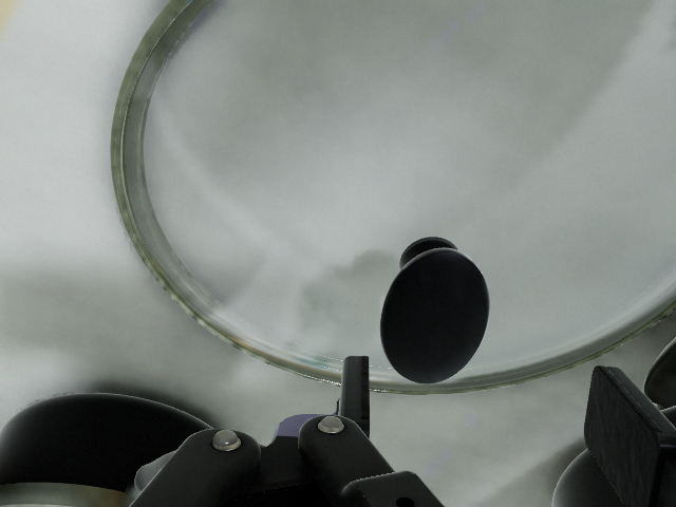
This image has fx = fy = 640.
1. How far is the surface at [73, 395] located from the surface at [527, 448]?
25.6 centimetres
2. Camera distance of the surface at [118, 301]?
29.6 centimetres
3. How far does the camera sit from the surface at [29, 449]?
31.9 centimetres
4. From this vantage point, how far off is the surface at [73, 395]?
34.3 centimetres
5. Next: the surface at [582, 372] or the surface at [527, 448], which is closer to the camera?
the surface at [582, 372]
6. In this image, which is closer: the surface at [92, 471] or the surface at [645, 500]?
the surface at [645, 500]
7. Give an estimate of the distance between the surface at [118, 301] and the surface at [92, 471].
8.5 centimetres
